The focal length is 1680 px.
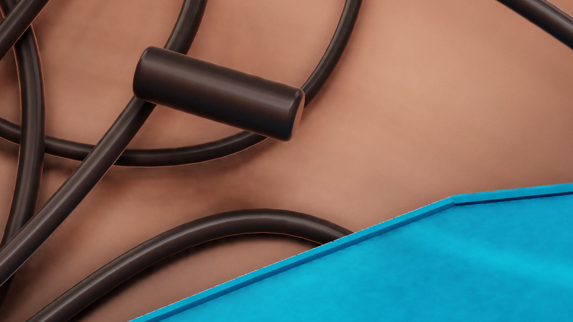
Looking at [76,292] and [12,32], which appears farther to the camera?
[12,32]

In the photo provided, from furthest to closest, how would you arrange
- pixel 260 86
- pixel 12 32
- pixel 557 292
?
pixel 12 32
pixel 260 86
pixel 557 292

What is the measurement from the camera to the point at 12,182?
0.448 m

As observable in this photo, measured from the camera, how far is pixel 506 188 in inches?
17.79

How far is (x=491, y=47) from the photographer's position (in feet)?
1.564

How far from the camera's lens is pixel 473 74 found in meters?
0.471

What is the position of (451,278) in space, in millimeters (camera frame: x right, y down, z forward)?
(38, 27, 385)

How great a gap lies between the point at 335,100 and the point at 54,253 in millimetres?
89

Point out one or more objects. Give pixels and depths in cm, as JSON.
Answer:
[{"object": "black cables", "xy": [256, 118], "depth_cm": 41.4}]

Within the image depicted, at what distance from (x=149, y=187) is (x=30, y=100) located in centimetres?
3.9

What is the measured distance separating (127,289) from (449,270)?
90 millimetres

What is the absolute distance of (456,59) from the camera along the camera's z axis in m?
0.474

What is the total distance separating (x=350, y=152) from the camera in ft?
1.497

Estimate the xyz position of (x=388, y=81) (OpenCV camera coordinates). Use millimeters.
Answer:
(28, -22, 469)

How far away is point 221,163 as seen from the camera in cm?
45.3

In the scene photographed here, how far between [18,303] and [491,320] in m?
0.128

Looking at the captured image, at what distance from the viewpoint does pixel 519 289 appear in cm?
37.4

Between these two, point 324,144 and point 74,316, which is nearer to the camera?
point 74,316
